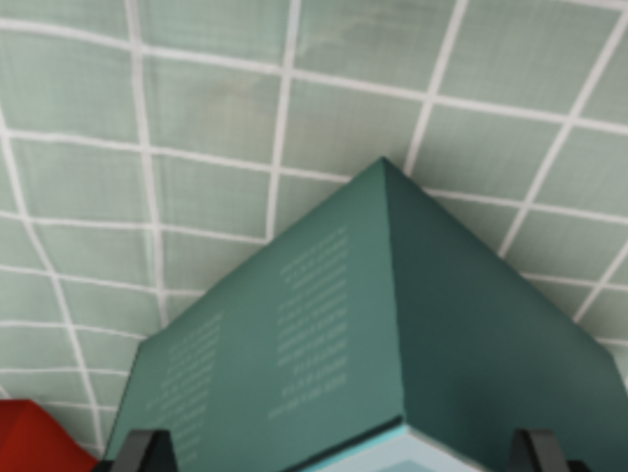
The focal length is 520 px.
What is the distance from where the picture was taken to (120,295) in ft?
0.80

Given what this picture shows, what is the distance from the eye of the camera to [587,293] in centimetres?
22.3

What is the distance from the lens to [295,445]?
0.14 metres

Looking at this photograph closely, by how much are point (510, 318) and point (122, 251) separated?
0.15 meters

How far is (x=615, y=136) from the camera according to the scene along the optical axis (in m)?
0.16

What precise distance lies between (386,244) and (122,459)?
0.274 feet

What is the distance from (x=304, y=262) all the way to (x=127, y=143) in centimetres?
7.4

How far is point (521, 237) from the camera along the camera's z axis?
0.662 feet

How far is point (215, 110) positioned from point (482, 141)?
0.09 meters

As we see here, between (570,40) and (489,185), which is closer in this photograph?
(570,40)

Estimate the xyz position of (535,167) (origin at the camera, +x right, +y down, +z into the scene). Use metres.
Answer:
(0.080, -0.026, 0.176)

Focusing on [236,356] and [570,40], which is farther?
[236,356]

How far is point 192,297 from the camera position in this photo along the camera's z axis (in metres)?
0.24

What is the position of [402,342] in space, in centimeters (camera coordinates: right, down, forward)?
(2.3, 2.5, 13.2)

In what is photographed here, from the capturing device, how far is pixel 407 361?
130 mm

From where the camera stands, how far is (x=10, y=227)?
21.4 cm

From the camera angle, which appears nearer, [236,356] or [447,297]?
[447,297]

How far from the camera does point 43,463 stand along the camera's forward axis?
0.32 metres

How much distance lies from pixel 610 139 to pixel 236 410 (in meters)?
0.15

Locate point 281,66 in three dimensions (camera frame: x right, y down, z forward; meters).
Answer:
(-0.009, -0.054, 0.157)

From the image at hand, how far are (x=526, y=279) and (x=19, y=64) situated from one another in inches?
8.04
